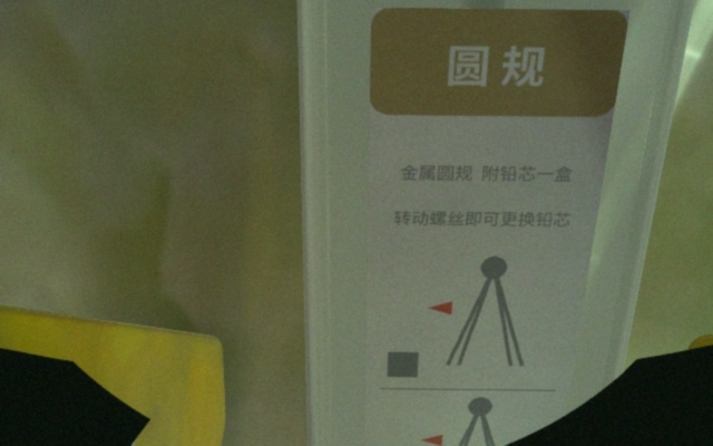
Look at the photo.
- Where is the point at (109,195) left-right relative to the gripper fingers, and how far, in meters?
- left: 0.048 meters
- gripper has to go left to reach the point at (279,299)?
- yes
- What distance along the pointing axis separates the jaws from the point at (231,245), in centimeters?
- 0.7 centimeters
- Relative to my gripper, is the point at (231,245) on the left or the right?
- left
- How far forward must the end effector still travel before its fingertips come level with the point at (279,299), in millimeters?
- 9 millimeters
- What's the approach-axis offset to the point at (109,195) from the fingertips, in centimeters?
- 0.5 centimeters
